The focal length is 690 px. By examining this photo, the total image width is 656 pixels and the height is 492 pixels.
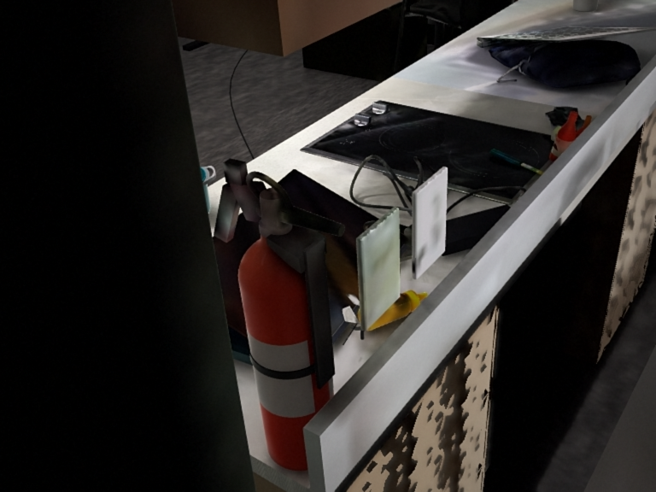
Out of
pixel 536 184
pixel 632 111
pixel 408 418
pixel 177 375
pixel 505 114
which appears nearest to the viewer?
pixel 177 375

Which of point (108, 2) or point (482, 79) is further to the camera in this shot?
point (482, 79)

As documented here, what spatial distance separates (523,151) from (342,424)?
867 millimetres

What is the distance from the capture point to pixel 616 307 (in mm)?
1984

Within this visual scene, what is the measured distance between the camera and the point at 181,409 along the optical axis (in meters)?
0.536

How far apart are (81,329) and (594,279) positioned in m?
1.660

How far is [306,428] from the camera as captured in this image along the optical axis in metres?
0.713

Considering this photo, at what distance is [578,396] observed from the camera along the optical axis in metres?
2.028

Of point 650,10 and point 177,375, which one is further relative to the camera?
point 650,10

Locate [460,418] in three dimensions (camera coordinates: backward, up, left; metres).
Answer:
(-1.105, -0.274, -0.212)

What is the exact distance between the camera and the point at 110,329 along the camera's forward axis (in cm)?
45.0

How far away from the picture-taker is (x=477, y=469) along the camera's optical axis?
1.278 metres

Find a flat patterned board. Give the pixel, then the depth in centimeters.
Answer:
(595, 32), 177.1 centimeters

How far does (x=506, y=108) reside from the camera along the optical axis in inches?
63.50

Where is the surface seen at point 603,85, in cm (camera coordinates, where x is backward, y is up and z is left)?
(-169.0, 39.1, -67.2)

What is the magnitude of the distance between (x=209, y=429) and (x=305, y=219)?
0.650 ft

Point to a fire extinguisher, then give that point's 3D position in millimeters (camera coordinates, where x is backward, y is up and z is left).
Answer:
[293, 350], at (-691, -104, 34)

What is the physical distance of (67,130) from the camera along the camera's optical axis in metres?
0.380

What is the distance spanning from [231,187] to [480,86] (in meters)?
1.220
